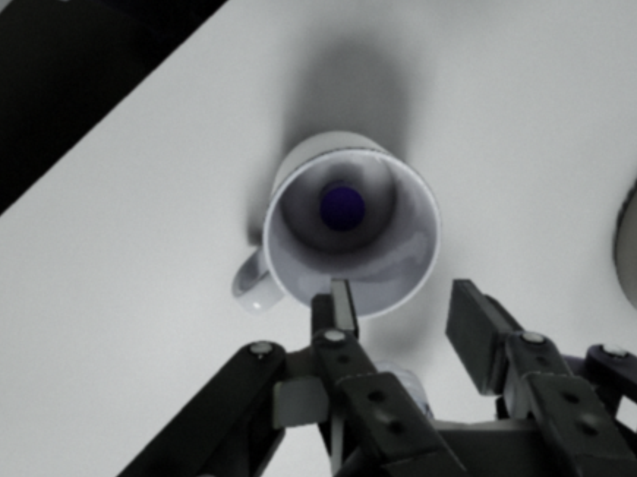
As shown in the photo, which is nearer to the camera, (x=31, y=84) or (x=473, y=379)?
(x=473, y=379)

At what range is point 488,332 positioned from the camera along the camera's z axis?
131 mm

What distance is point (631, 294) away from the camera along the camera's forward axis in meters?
0.34

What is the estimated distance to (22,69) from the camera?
0.97 m

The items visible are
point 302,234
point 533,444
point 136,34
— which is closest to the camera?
point 533,444

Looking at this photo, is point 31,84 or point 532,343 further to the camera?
point 31,84

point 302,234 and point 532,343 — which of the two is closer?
point 532,343

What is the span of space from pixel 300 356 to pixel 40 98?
1.08 m

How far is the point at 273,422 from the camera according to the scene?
0.11 m

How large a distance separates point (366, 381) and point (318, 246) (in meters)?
0.23

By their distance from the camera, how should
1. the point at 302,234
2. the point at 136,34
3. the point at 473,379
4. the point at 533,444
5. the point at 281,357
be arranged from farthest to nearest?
1. the point at 136,34
2. the point at 302,234
3. the point at 473,379
4. the point at 281,357
5. the point at 533,444

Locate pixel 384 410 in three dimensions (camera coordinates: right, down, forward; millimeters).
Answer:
(12, 32, 85)

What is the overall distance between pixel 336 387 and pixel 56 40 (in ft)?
3.58

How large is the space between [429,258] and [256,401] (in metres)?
0.15

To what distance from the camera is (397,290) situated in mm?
246

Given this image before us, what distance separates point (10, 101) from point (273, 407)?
3.671 ft

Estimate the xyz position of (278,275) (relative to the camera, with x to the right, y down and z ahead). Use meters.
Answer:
(-0.019, 0.019, 0.232)

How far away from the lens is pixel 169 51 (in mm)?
967

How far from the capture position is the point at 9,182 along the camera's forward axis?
3.389 feet

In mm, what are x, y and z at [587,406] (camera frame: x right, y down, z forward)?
(52, 32, 88)

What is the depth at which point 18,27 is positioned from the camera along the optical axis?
3.098ft

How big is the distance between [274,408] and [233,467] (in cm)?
2.1

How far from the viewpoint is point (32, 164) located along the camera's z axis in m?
1.02
